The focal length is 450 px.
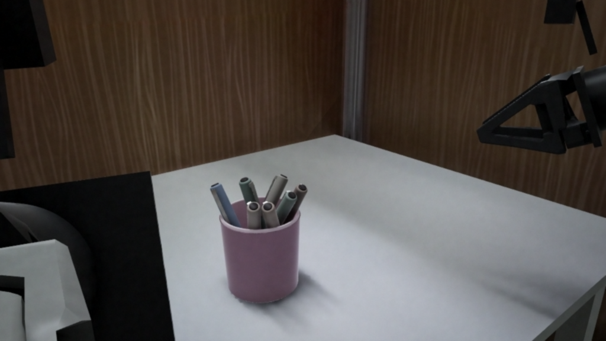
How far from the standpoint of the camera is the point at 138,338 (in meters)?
0.160

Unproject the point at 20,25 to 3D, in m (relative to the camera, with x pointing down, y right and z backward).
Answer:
(-0.049, -0.095, -0.152)

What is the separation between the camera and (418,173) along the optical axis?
895 mm

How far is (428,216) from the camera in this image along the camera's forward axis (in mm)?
712

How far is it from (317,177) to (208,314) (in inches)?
17.01

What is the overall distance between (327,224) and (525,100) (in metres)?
0.354

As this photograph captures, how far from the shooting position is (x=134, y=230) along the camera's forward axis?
0.535 ft

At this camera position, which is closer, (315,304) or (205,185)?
(315,304)

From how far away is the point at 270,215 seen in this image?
18.09 inches

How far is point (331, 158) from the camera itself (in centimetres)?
98.5

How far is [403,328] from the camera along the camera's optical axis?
0.466 meters

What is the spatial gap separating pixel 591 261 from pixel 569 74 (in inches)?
11.37

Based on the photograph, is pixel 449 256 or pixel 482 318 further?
pixel 449 256

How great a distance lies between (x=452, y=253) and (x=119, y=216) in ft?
1.730

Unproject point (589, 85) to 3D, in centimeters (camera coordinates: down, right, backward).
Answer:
(-7.5, 25.2, -39.6)

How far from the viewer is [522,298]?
1.682ft

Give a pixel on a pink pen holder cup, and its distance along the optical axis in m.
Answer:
[250,261], 0.487 m

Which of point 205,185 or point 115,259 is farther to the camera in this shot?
point 205,185
